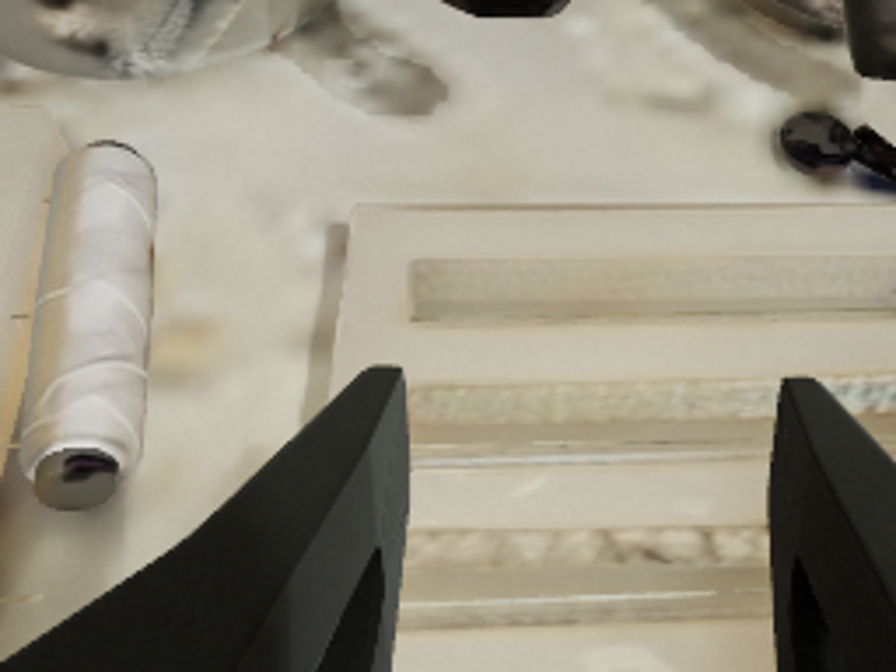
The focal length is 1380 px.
### Tell me the width of the white thread spool in the real world. I need it in meters. Answer in JSON.
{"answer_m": 0.029}

### Along the viewing direction, how far away is the white thread spool in meters? Answer in JSON.
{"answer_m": 0.356}

